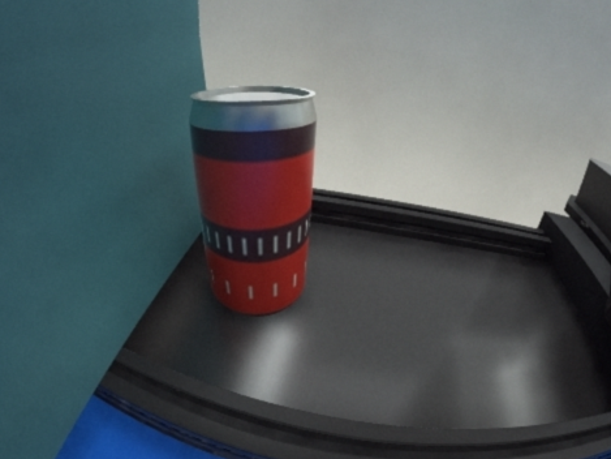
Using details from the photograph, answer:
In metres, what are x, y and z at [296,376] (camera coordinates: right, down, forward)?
(-0.003, 0.065, 0.120)

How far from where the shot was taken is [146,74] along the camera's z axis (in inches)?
4.88

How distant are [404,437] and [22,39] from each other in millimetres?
190

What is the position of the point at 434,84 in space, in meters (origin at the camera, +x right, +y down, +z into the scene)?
(0.181, -0.197, 0.347)

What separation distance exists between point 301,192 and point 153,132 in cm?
9.0

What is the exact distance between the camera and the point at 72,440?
0.072 metres

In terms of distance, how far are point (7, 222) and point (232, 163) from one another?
8.4 cm

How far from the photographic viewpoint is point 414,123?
1.258 ft

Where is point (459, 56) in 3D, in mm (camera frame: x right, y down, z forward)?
(214, -230, 318)

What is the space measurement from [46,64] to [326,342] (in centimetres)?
17.1

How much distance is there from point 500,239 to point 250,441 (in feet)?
0.711

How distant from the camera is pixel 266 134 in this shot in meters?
0.094

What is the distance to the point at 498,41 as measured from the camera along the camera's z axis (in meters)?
0.289

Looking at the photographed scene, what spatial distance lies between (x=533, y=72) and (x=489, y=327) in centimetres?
38.8

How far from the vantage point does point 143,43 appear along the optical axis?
0.116m

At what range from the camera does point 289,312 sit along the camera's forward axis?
15.2 cm

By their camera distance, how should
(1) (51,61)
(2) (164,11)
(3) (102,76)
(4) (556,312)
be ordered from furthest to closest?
(4) (556,312)
(2) (164,11)
(3) (102,76)
(1) (51,61)

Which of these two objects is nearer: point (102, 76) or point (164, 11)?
point (102, 76)

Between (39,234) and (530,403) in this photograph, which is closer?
(39,234)

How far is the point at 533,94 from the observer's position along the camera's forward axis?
313 mm

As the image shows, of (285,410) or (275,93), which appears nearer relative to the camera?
(285,410)

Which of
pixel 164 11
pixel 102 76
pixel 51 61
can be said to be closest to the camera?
pixel 51 61

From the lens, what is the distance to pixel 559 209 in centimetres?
38.9
